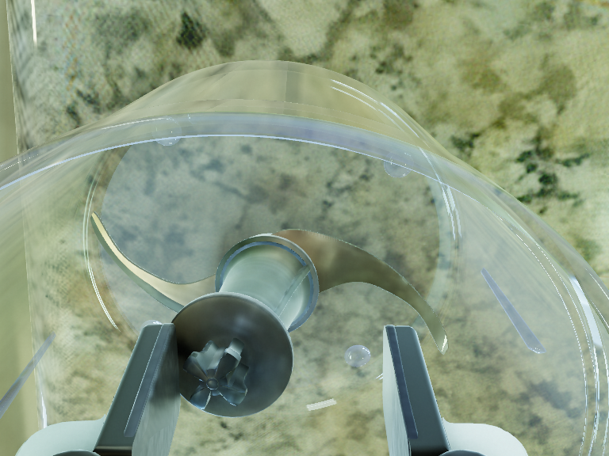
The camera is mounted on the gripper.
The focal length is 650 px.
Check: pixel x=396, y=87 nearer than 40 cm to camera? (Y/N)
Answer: Y
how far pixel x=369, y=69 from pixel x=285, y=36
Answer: Somewhere around 2.5 cm.
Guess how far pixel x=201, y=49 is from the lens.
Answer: Roughly 18.1 cm.
